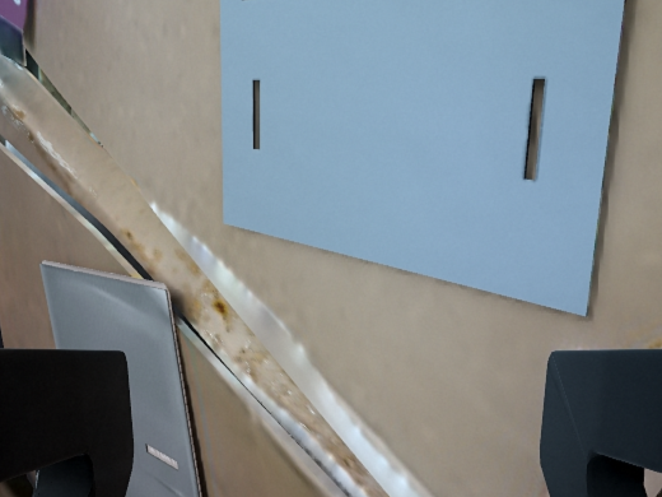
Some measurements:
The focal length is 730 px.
**Give me the depth of the light grey plate @ (443, 163). I need it in centimetres. Roughly is fine.**
Approx. 25 cm

**Estimate depth: the spot at pixel (279, 161). I need it in centimetres. Roughly is fine.**
Approx. 32 cm

**Length of the straight line joining the spot at pixel (427, 0) and the light grey plate @ (443, 163) in centimetres? Roughly is fine.**
Approx. 5 cm

**I want the one farther from the camera, the spot at pixel (610, 259) or the spot at pixel (427, 0).**
The spot at pixel (427, 0)

**When you look at this photo, can you tell me which of the two, the spot at pixel (544, 244) or the spot at pixel (147, 412), is positioned farther away from the camera that took it?**
The spot at pixel (147, 412)

**What's the depth to the spot at pixel (577, 26) in centimetres? Roughly is fine.**
Approx. 21 cm

